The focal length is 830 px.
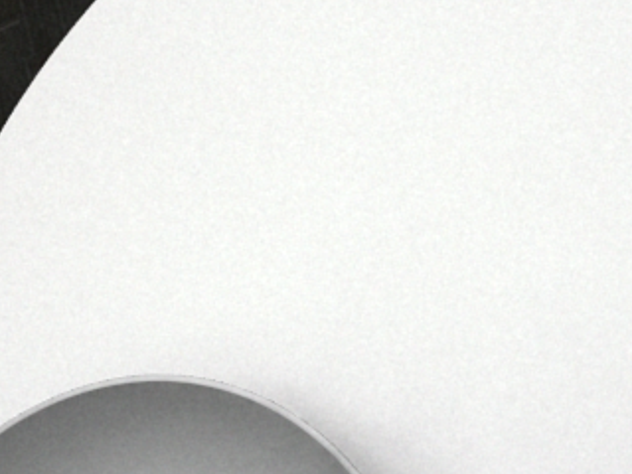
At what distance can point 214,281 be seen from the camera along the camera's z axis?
33.1 cm

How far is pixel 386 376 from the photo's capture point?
29.4 cm

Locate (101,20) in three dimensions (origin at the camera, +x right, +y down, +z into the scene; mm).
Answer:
(-99, -101, 403)

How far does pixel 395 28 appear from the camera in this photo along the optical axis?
1.149ft

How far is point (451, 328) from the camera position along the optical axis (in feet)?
0.961

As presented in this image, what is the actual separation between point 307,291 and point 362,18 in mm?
123

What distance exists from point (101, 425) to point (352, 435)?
83 millimetres

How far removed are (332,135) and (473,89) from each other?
59mm

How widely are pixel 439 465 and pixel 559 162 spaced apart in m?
0.120

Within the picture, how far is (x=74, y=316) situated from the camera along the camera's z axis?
345 millimetres

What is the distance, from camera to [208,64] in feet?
1.226

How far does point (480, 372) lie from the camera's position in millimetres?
284

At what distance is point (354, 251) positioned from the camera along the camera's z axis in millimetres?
317

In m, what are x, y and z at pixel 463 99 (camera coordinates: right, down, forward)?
(0.059, -0.055, 0.327)

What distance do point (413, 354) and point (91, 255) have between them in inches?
5.67

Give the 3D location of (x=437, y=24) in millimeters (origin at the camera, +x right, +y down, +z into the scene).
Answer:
(51, -88, 345)

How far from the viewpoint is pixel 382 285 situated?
30.8cm
